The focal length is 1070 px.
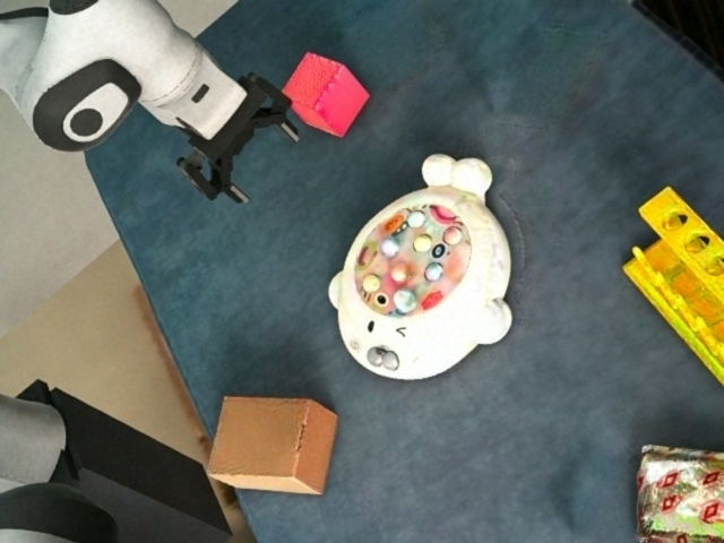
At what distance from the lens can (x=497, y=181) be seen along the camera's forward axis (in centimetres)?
123.8

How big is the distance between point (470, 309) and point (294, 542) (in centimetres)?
31.2

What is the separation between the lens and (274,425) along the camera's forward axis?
115.5cm

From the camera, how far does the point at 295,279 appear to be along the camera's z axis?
1.315m

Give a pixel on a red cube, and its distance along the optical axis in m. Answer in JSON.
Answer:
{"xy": [336, 103], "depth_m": 1.358}

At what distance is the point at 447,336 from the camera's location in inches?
44.82

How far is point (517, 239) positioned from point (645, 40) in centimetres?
27.8

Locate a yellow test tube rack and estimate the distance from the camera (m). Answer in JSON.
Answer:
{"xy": [683, 283], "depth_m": 1.062}

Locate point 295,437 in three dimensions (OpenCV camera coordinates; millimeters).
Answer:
(-70, 175, 1136)

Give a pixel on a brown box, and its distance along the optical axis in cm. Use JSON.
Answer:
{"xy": [296, 450], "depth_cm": 112.8}

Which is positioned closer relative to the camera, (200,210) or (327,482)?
(327,482)

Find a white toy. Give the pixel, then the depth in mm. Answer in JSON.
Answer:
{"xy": [430, 296], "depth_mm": 1150}

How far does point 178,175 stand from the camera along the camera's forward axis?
150.3 centimetres

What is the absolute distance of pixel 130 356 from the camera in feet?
6.923

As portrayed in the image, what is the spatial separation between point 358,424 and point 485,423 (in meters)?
0.151

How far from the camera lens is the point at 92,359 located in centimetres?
215.8

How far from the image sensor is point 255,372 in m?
1.280

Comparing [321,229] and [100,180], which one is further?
[100,180]

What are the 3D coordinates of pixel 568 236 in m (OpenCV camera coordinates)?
(0.223, -0.037, 1.160)

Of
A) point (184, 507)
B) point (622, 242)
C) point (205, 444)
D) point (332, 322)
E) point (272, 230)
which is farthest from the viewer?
point (205, 444)

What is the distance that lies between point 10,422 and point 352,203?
494 millimetres
